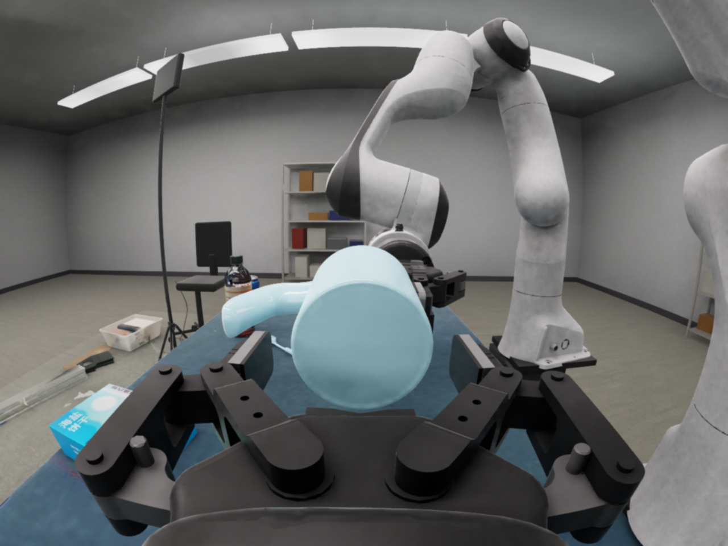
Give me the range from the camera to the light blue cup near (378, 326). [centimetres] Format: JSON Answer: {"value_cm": 14.9}
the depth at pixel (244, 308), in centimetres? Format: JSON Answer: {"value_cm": 19.3}
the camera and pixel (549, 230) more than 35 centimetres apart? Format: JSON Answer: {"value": true}
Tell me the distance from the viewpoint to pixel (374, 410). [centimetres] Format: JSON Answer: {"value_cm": 46.2}
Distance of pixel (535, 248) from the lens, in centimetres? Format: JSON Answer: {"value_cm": 58.0}
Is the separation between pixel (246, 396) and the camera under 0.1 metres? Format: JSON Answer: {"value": true}
